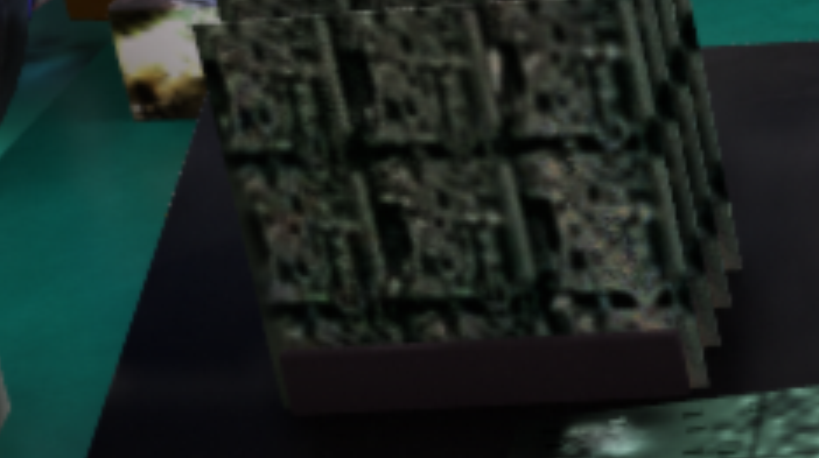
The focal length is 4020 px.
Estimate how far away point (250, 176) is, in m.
1.32
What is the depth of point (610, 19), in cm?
127.6
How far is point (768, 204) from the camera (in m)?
1.45
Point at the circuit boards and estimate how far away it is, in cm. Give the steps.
Location: (484, 208)
Edge pixels: (238, 220), (671, 188)
Apparent size = sqrt((671 - 238)^2 + (220 - 188)^2) = 434 px
Actual size: about 15.0 cm
Distance from the camera = focal length * actual size / apparent size = 4020 * 15.0 / 434 = 138.9 cm
